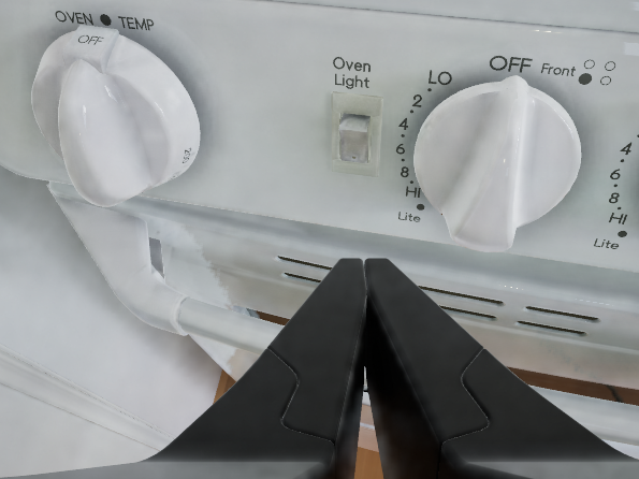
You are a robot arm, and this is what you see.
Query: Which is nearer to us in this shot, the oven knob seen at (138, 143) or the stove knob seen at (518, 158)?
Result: the stove knob
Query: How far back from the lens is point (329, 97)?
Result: roughly 20.1 centimeters
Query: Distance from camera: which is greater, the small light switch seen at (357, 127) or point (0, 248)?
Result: point (0, 248)
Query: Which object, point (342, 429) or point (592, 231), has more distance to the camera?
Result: point (592, 231)
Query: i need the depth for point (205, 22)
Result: roughly 19.4 centimeters
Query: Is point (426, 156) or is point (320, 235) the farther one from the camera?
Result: point (320, 235)
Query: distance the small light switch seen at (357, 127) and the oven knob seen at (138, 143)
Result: roughly 7.5 centimeters
